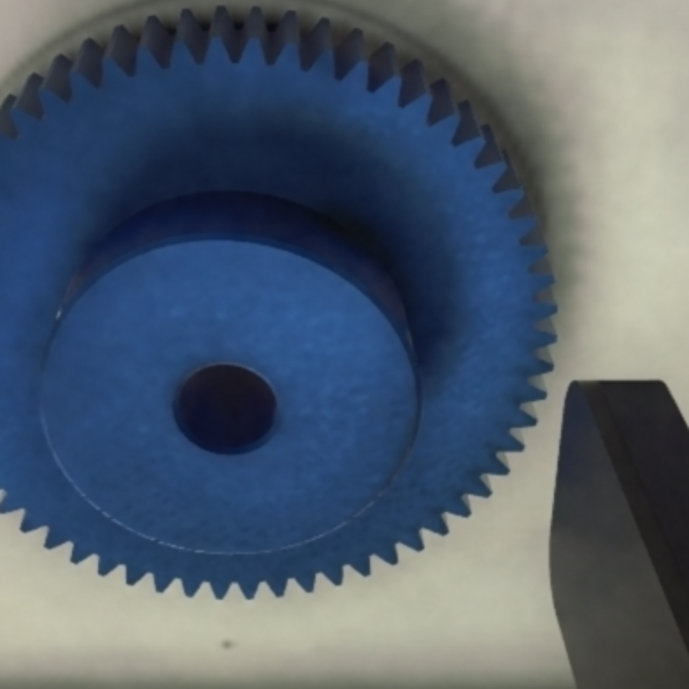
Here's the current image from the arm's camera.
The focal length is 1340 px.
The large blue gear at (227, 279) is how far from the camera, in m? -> 0.114 meters
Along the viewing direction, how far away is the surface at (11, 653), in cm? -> 15.9 centimeters
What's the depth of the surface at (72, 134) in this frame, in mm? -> 117 millimeters
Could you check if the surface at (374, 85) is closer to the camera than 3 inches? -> no
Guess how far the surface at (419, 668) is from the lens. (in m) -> 0.163 meters
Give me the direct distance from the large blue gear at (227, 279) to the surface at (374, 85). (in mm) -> 22 millimeters
